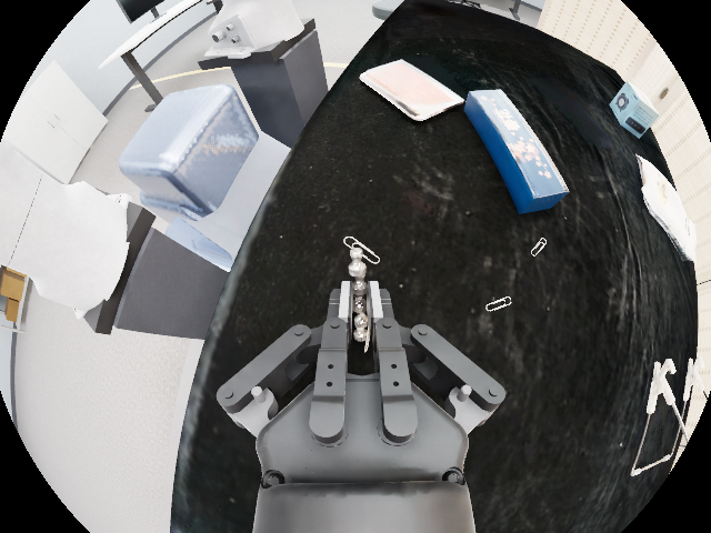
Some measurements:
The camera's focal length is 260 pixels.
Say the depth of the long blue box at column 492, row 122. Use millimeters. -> About 225 mm
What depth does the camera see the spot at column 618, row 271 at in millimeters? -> About 197 mm
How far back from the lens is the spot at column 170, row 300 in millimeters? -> About 318 mm
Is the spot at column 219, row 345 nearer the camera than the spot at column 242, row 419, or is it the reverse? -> The spot at column 242, row 419
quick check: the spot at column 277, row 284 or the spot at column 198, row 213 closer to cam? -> The spot at column 277, row 284
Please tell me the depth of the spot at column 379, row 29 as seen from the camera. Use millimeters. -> About 364 mm
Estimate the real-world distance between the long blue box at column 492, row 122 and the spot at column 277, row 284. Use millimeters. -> About 278 mm
